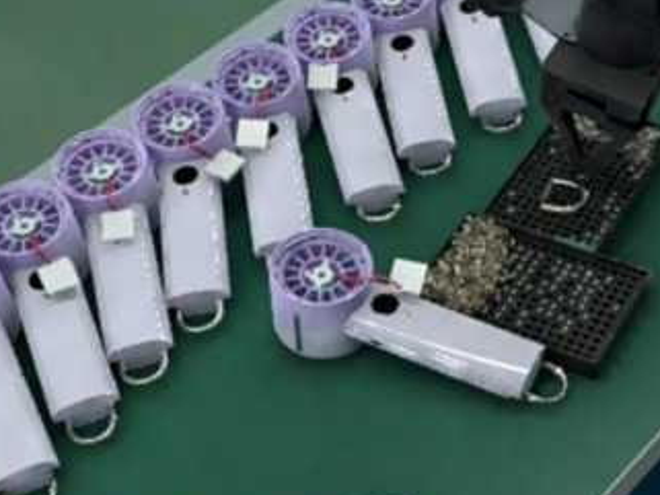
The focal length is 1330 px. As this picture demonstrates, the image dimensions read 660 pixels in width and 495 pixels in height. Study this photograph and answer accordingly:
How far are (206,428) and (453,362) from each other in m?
0.156

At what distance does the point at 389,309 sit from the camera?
0.813 m

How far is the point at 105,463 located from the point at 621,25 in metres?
0.399

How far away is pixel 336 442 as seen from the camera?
0.794 m

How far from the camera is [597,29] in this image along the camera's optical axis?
2.556 feet

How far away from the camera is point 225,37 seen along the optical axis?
1107 millimetres

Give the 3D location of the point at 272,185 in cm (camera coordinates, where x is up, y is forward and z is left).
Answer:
(4.1, 91.9, 3.8)

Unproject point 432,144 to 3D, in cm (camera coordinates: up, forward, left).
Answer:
(7.2, 94.2, -7.2)

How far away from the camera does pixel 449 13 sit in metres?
1.026

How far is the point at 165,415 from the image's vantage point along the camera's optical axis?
0.829m

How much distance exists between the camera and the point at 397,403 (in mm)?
808

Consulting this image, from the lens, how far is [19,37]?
1144mm

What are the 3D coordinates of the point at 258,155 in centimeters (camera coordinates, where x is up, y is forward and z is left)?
(6.3, 93.8, 4.8)

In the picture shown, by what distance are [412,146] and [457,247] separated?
98mm

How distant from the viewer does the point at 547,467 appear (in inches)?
29.81
